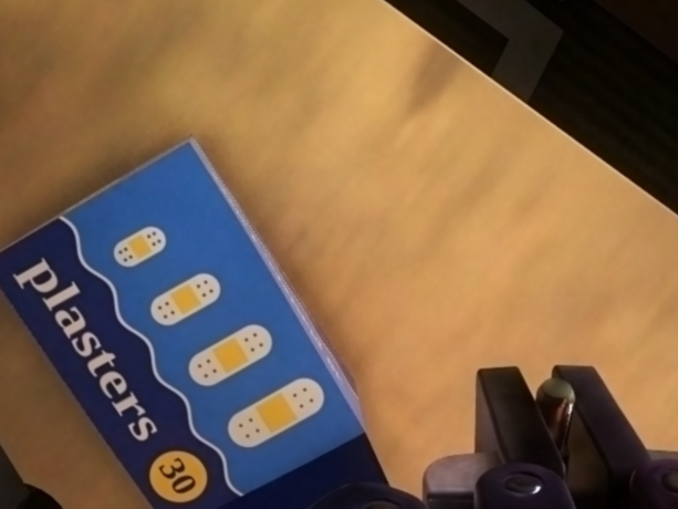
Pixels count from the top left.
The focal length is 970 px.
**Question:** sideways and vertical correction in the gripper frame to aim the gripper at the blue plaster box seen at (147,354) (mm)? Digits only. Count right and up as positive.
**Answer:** -92, -38

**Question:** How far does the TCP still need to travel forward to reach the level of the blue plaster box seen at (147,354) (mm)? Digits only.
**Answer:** 119

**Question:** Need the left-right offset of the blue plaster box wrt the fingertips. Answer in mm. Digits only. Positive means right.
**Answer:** -92

